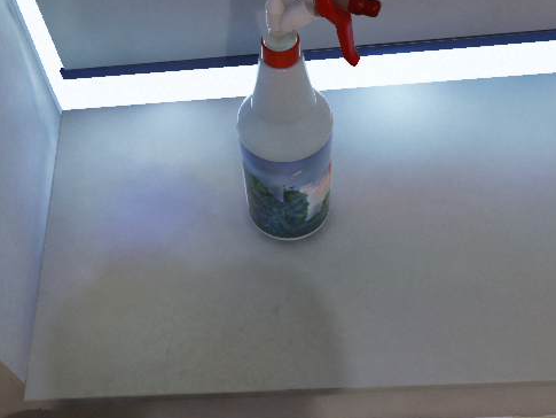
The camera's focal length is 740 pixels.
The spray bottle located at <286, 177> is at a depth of 66.7 centimeters.
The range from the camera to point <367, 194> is 79.7 centimeters.
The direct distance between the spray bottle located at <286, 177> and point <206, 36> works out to 23.9 centimeters.
